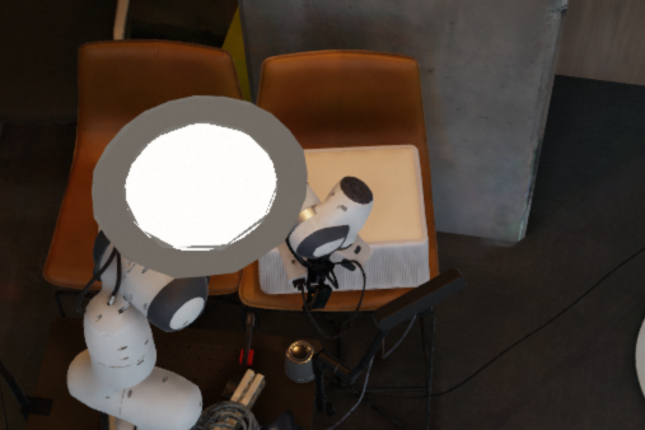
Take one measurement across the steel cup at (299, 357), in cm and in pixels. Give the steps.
Physical span ≈ 9.6 cm
Opposite edges: (298, 382), (300, 339)
Apparent span = √((300 − 298)² + (382 − 339)²) = 43 px
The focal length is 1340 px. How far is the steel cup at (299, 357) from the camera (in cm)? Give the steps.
Distance from the camera = focal length × physical span / apparent span = 1340 × 9.6 / 43 = 299.2 cm
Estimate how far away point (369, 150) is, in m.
3.013
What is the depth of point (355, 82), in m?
3.053
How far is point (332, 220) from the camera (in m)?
2.467
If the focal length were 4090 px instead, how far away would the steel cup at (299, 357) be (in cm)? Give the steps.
Distance from the camera = focal length × physical span / apparent span = 4090 × 9.6 / 43 = 913.1 cm
